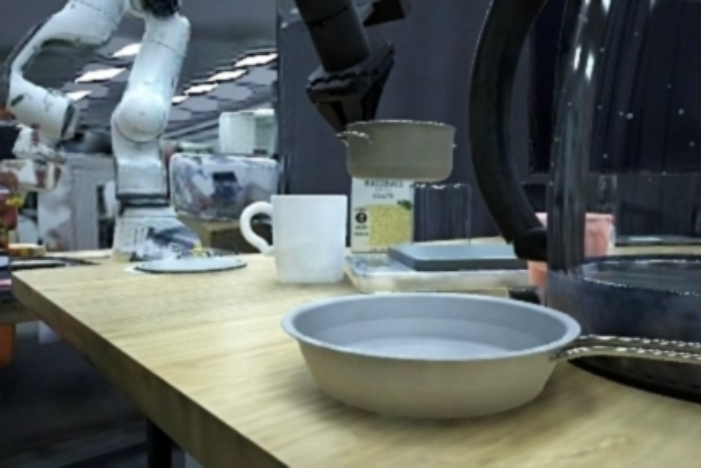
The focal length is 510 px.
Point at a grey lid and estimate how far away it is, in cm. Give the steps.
Location: (197, 267)
Edge pixels: (157, 261), (244, 261)
Span in the image = 244 - 157 = 87 px
Actual span ≈ 10.0 cm
Depth = focal length · actual span / span in the image = 510 · 10.0 / 87 = 58.6 cm
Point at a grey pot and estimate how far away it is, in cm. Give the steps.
Location: (406, 148)
Edge pixels: (347, 151), (452, 151)
Span in the image = 452 - 347 = 105 px
Actual span ≈ 10.9 cm
Depth = focal length · actual span / span in the image = 510 · 10.9 / 105 = 52.9 cm
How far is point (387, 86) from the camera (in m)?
1.973
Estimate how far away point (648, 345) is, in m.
0.185
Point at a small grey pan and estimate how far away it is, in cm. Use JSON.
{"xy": [374, 335], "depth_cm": 26.3}
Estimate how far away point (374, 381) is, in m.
0.170
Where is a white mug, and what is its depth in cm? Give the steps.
Location: (305, 247)
Edge pixels: (247, 239), (345, 239)
Span in the image = 345 - 247 = 98 px
Actual span ≈ 9.1 cm
Depth = focal length · actual span / span in the image = 510 · 9.1 / 98 = 47.4 cm
